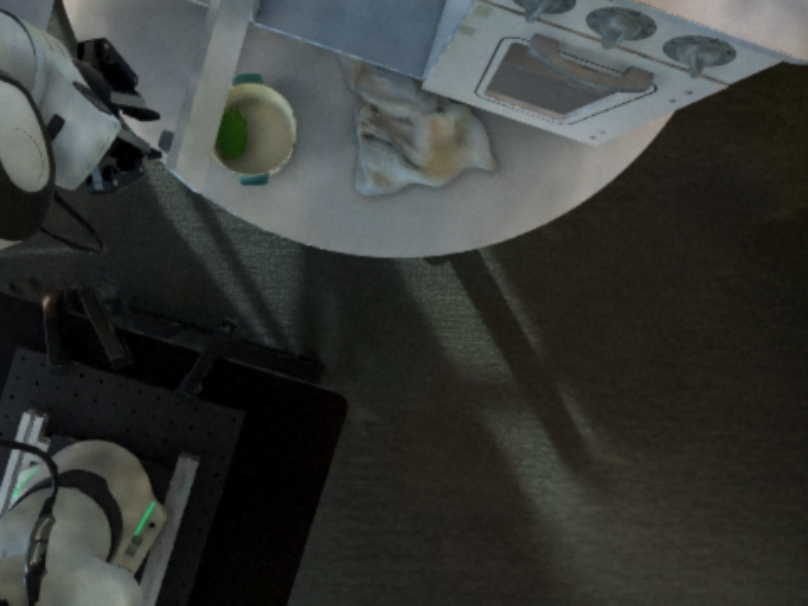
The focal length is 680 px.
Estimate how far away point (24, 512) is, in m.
0.634
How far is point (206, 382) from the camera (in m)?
0.896
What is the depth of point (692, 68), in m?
0.595
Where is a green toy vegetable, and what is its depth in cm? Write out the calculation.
Pixel: (233, 123)
Opposite edges: (233, 107), (233, 159)
Span in pixels = 159 - 107 = 52 px
Physical span ≈ 7.2 cm
Depth = focal length * physical span / span in pixels = 680 * 7.2 / 52 = 94.2 cm
